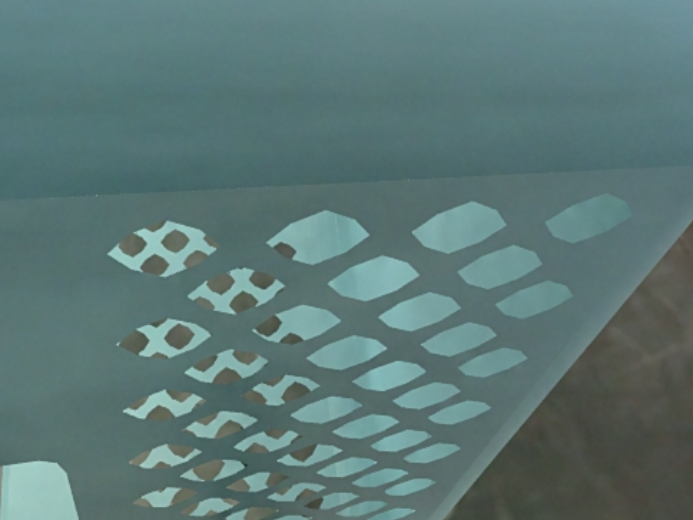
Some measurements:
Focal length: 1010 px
shallower of the spot at pixel (120, 366) and the spot at pixel (453, 27): the spot at pixel (453, 27)
closer one (the spot at pixel (560, 331), the spot at pixel (136, 178)): the spot at pixel (136, 178)
shallower of the spot at pixel (477, 429) and the spot at pixel (3, 318): the spot at pixel (3, 318)
the spot at pixel (46, 75) range from camera: 0.06 m
